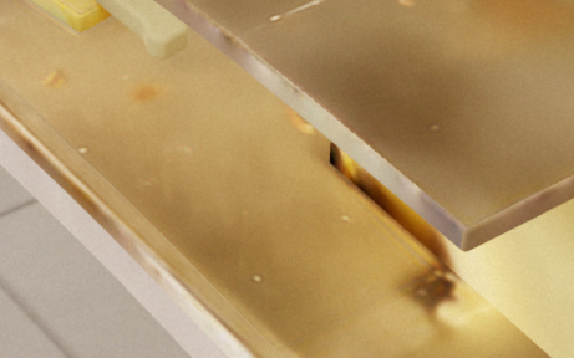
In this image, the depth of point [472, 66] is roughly 1.65 m.
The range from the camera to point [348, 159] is 2.03 m.
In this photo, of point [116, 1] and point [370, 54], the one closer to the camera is point [370, 54].
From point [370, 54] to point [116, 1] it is 0.51 m.
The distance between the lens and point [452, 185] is 1.57 m.
